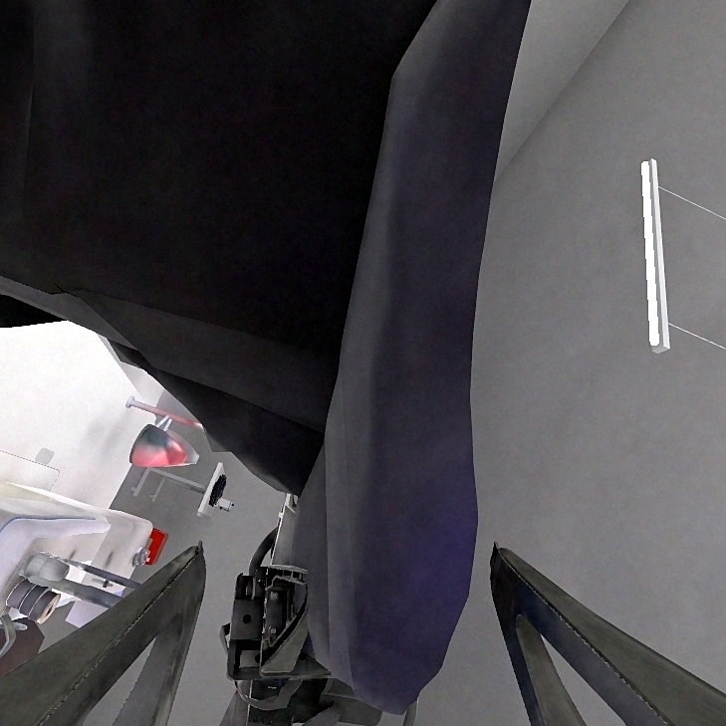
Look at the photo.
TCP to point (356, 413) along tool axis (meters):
0.01
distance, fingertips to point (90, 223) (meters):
0.15
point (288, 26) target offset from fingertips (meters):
left 0.01; up 0.15; forward 0.02
